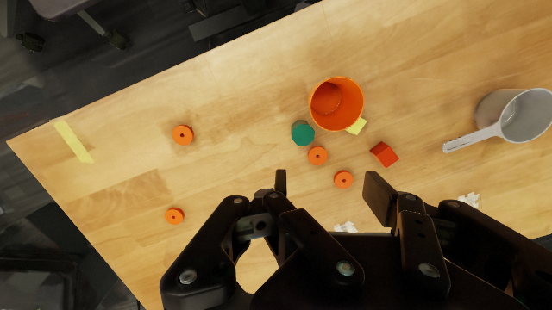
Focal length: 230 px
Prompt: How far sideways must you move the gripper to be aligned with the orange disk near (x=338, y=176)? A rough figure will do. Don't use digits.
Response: Right by eight centimetres

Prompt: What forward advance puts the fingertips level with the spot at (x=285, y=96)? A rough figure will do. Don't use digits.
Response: Twenty-five centimetres

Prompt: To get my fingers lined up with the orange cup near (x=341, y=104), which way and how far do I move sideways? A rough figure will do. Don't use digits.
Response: Right by seven centimetres

